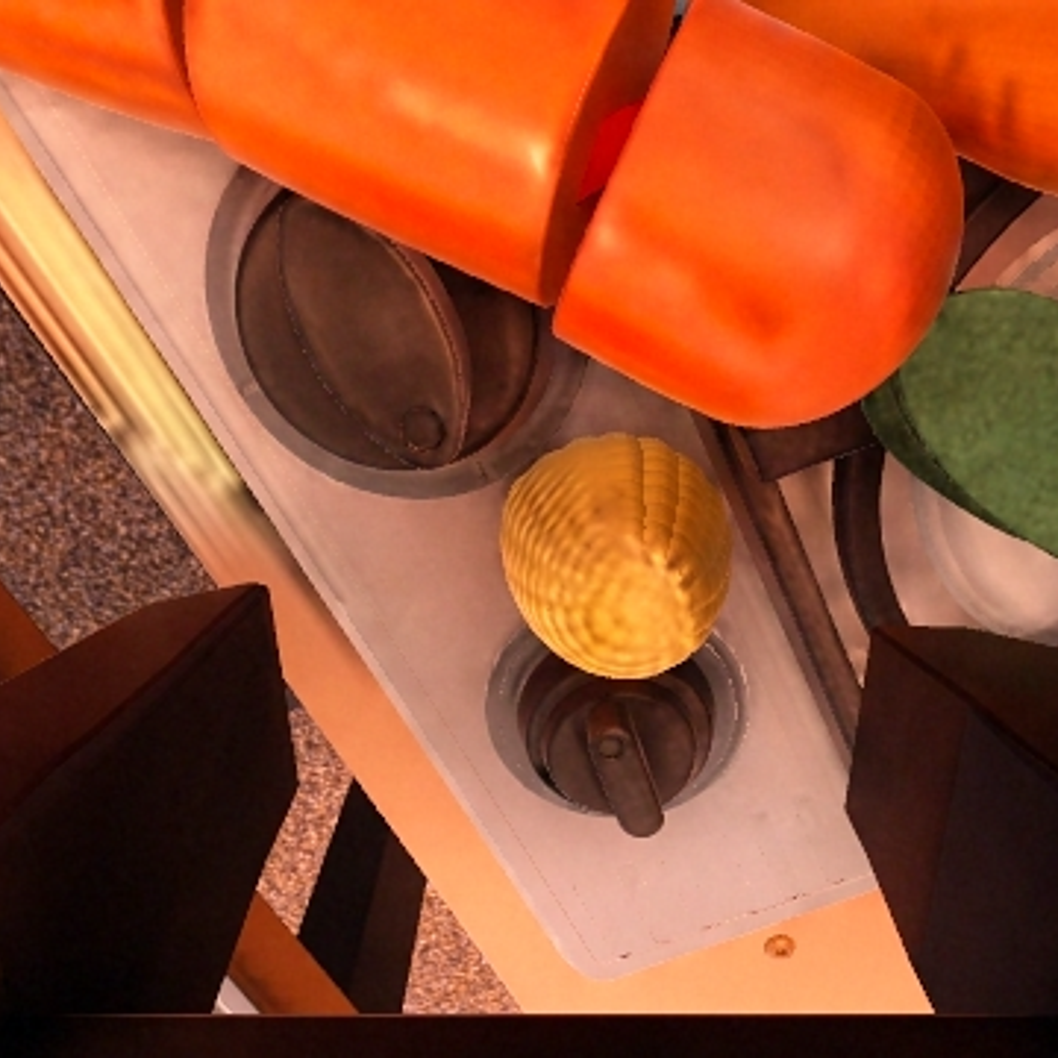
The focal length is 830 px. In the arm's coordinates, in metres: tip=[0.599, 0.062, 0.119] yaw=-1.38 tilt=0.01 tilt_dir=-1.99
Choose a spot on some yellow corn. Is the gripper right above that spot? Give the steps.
Yellow corn: at (624, 577)
Where the gripper would land: (579, 544)
Gap right in the picture ~ 0.006 m
Gap up in the picture ~ -0.003 m
Picture right, in the arm's axes = (cos(yaw), sin(yaw)) = (cos(-1.38), sin(-1.38)) = (0.190, -0.982)
Picture up, in the arm's axes = (-sin(yaw), cos(yaw)) = (0.982, 0.190)
Move = gap right * picture right + gap up * picture up = 0.006 * (0.190, -0.982) + (-0.003) * (0.982, 0.190) = (-0.002, -0.006) m
Goal = tip + move = (0.599, 0.062) + (-0.002, -0.006) = (0.597, 0.056) m
Length of the move = sqrt((-0.002)**2 + (-0.006)**2) = 0.006 m
Lined up (within 0.02 m)? 0.006 < 0.02, so yes
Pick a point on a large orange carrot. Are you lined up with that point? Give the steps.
Large orange carrot: at (759, 218)
Where the gripper would land: (579, 544)
Gap right in the picture ~ 0.016 m
Gap up in the picture ~ 0.040 m
Picture right, in the arm's axes = (cos(yaw), sin(yaw)) = (cos(-1.38), sin(-1.38)) = (0.190, -0.982)
Picture up, in the arm's axes = (-sin(yaw), cos(yaw)) = (0.982, 0.190)
Move = gap right * picture right + gap up * picture up = 0.016 * (0.190, -0.982) + 0.040 * (0.982, 0.190) = (0.042, -0.008) m
Goal = tip + move = (0.599, 0.062) + (0.042, -0.008) = (0.641, 0.054) m
Length of the move = sqrt(0.042**2 + (-0.008)**2) = 0.043 m
Lined up (within 0.02 m)? 0.043 >= 0.02, so no
